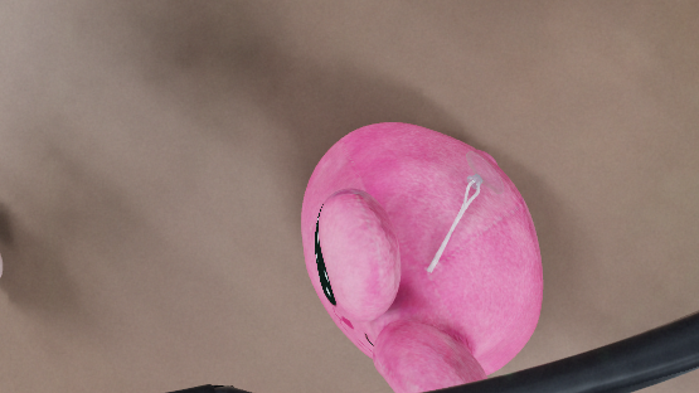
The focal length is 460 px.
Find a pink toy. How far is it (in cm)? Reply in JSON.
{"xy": [447, 266], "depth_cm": 22.3}
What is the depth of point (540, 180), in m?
0.372
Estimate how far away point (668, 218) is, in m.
0.374
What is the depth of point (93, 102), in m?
0.368
